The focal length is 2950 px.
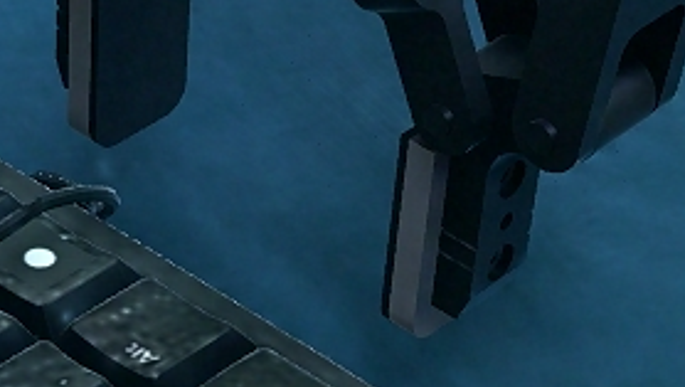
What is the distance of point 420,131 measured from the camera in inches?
17.13

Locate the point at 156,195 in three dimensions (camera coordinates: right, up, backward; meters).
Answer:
(-0.032, 0.000, -0.513)

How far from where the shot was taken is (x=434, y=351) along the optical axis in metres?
0.485

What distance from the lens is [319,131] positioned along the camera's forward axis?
0.532 m

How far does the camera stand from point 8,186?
0.483 m

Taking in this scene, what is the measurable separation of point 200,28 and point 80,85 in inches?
2.85

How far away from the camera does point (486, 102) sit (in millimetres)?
429

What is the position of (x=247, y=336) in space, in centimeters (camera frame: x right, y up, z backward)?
(-1.5, -2.2, -45.7)

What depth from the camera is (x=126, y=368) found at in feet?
1.449

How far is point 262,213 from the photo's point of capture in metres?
0.511

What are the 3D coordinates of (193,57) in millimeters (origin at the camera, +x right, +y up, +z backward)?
(-28, 25, -548)

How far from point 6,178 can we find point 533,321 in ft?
0.298

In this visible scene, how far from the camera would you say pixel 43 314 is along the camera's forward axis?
45.1 cm

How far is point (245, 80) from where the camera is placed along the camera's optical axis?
543mm
